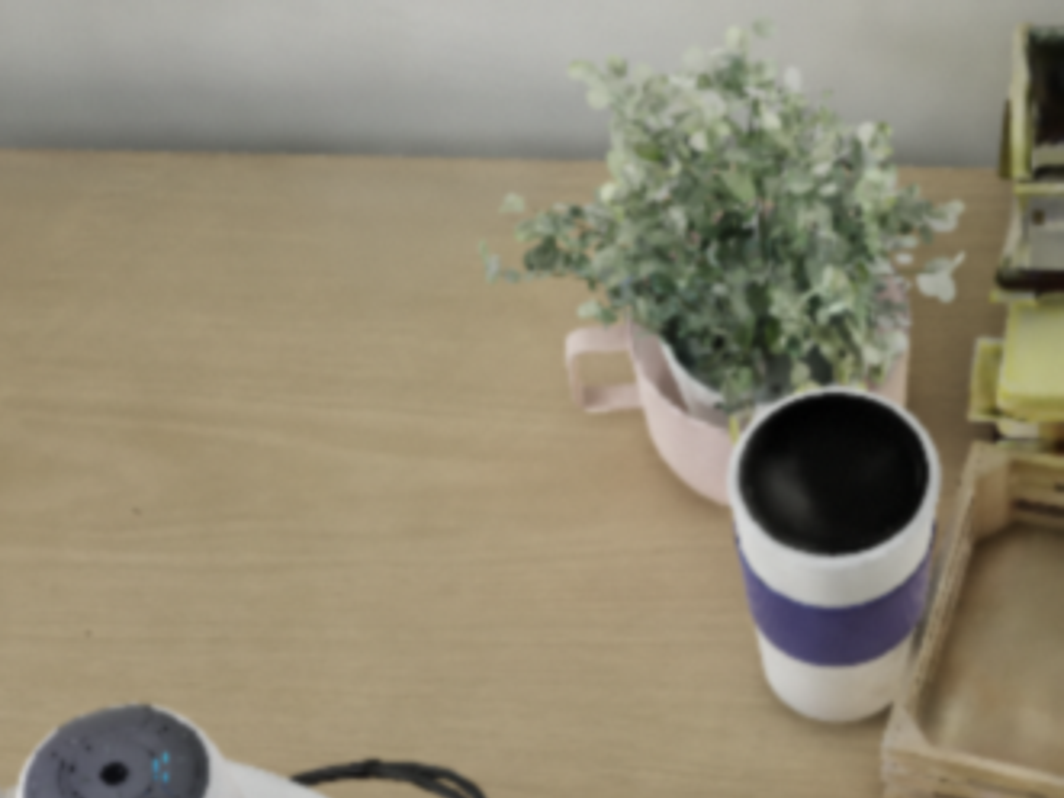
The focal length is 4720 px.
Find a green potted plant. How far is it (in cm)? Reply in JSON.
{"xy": [779, 339], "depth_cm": 206.9}
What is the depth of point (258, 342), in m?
2.277
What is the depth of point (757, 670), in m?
2.143
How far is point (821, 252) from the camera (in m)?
2.079
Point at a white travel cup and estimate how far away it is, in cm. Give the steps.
Location: (850, 622)
Opposite edges: (740, 555), (932, 555)
Apparent span = 932 − 740 = 192 px
Actual span ≈ 8.1 cm
Distance = focal length × actual span ÷ apparent span = 4720 × 8.1 ÷ 192 = 199.1 cm
